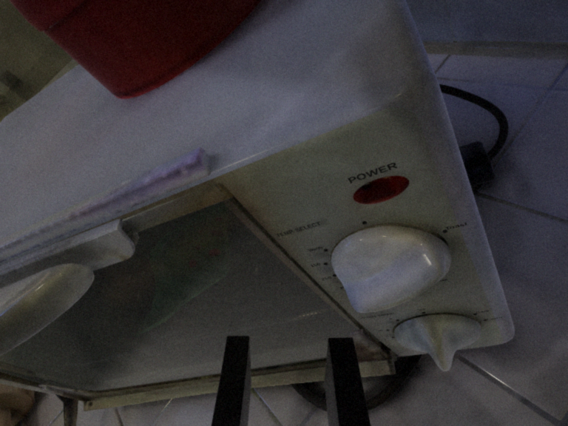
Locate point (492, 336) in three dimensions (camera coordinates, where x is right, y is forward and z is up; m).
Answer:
(0.107, 0.196, -0.064)

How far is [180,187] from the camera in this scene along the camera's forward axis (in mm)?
119

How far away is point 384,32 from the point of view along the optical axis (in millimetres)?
106

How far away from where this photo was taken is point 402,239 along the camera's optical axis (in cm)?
12.0

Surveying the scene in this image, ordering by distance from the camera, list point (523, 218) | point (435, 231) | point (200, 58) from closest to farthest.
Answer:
point (435, 231) → point (200, 58) → point (523, 218)

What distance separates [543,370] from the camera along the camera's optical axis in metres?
0.209

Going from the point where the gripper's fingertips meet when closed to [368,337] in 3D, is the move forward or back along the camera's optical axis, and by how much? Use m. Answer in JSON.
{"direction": "forward", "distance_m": 0.082}

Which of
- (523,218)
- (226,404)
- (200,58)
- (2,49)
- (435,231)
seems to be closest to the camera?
(226,404)

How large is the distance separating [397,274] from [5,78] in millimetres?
876

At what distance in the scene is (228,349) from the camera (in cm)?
10.8

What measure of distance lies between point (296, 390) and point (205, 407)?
0.291 ft

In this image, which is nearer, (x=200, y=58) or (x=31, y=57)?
(x=200, y=58)

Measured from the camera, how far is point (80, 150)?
0.618ft

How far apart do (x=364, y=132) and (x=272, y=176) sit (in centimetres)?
2.9

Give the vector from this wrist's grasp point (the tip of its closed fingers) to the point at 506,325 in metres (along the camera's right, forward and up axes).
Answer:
(0.108, 0.066, -0.008)

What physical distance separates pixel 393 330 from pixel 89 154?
170 mm

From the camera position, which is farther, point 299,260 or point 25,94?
point 25,94

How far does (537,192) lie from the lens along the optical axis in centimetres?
26.6

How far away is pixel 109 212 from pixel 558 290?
0.812ft

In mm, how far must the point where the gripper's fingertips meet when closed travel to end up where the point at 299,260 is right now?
38

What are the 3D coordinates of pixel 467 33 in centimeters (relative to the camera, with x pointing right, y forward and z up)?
(17.8, 37.0, 17.5)

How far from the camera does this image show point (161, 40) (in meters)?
0.162

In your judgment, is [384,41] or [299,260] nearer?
[384,41]

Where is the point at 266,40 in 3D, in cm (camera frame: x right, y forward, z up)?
(-0.7, 14.5, 6.6)

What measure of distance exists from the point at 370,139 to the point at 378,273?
0.052m

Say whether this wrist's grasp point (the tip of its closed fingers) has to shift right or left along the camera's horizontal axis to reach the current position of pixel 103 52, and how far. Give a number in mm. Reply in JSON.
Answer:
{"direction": "left", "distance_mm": 81}

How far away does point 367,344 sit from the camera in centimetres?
20.7
